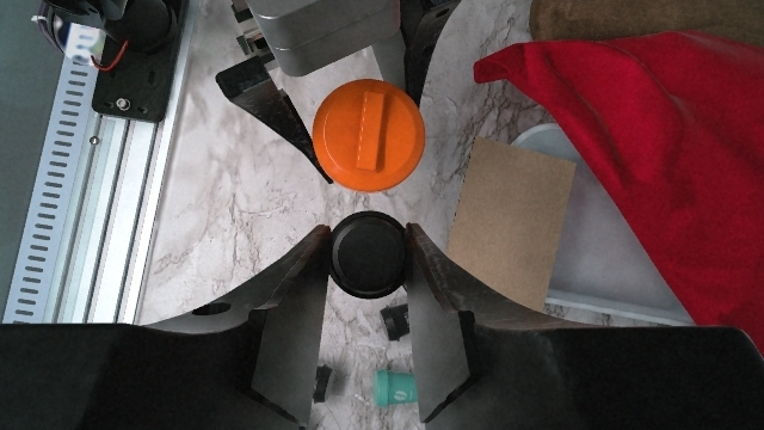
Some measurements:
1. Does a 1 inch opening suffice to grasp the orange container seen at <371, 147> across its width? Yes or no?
no
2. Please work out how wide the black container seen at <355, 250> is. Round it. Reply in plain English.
Roughly 1 inch.
